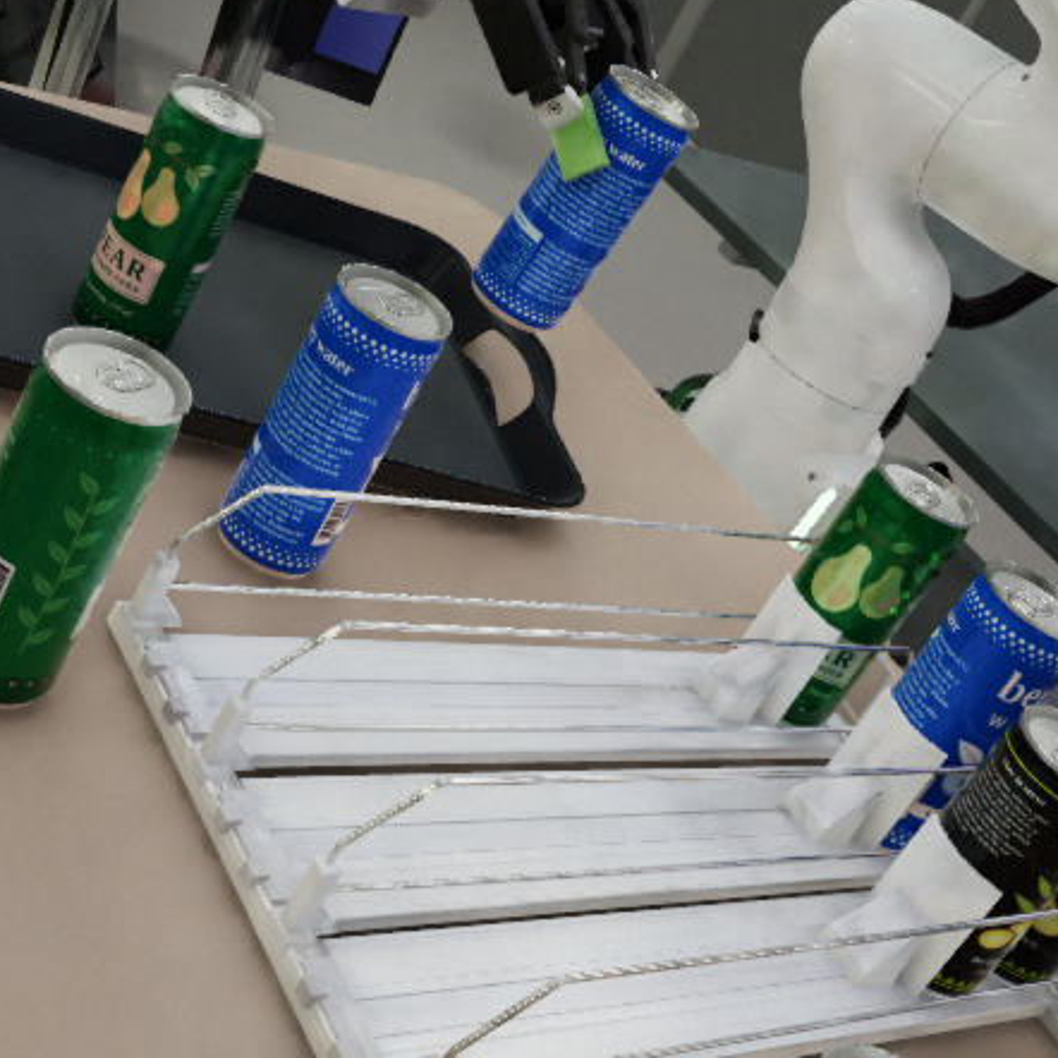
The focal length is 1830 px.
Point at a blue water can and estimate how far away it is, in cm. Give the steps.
Position in the image: (544, 259)
Edges: (498, 318), (661, 86)
Span in pixels = √((661 - 498)² + (318 - 86)²) = 284 px
Real span ≈ 14.1 cm
Depth = focal length × real span / span in pixels = 1830 × 14.1 / 284 = 90.9 cm
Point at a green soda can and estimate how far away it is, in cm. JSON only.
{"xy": [96, 436], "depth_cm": 58.6}
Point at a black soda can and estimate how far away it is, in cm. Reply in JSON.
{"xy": [1047, 827], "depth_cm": 69.4}
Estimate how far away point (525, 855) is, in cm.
69.2
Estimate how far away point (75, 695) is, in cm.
66.8
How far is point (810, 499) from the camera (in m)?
1.278
